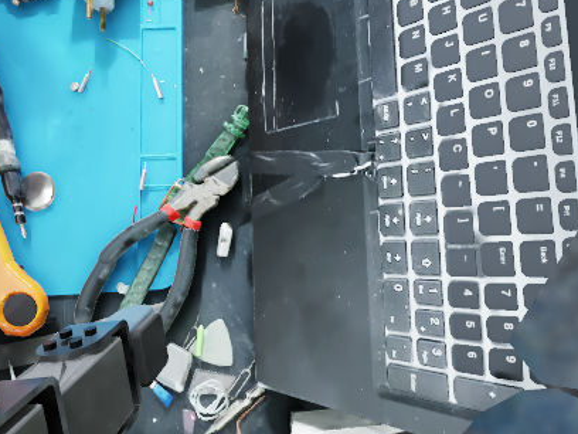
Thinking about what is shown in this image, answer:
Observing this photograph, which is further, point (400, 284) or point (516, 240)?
point (400, 284)

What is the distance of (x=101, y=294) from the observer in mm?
347

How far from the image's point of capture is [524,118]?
0.198m

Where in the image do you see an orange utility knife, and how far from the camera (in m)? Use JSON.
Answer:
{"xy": [17, 298], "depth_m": 0.330}

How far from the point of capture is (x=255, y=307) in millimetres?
322

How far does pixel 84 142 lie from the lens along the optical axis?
0.351 meters

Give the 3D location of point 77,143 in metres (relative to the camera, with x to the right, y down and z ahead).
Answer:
(-0.160, -0.056, 0.351)

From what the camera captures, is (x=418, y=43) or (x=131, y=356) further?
(x=418, y=43)

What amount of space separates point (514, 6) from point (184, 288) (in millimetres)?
264

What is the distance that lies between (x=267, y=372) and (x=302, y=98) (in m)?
0.187

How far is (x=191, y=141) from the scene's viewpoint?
0.347 meters

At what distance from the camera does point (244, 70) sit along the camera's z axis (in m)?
0.347

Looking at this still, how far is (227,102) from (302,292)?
6.21 inches

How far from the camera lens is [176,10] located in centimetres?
34.8

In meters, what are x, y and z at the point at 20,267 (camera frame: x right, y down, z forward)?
(-0.195, 0.036, 0.346)

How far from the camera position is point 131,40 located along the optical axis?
352mm

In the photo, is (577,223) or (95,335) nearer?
(95,335)

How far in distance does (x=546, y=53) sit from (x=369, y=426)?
241mm
